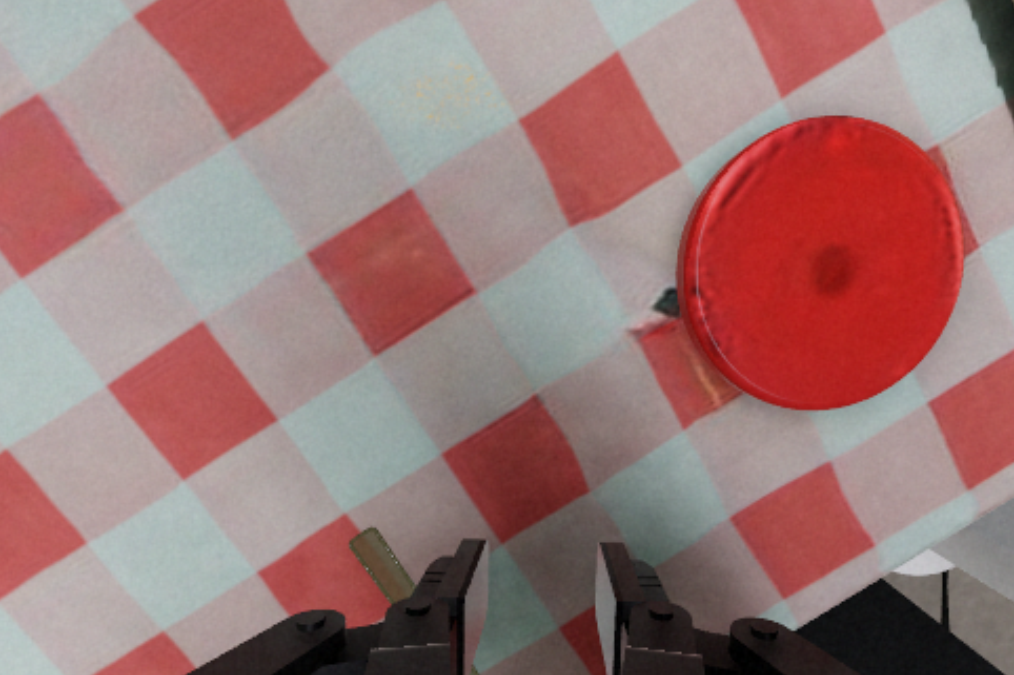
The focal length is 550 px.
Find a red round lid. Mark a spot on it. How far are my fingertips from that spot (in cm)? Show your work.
Where the fingertips would meet: pixel (542, 585), depth ~ 14.6 cm
Red round lid: pixel (813, 272), depth ~ 18.1 cm
Ahead = object depth - fingertip depth = 18.1 - 14.6 = 3.5 cm
Right of the fingertips ~ 8.9 cm
Down from the fingertips ~ -9.2 cm
Distance = sqrt(ahead**2 + right**2 + down**2) = sqrt(3.5**2 + 8.9**2 + (-9.2)**2) = 13.3 cm
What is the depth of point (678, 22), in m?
0.18
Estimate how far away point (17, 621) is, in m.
0.20
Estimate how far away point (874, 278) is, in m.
0.18
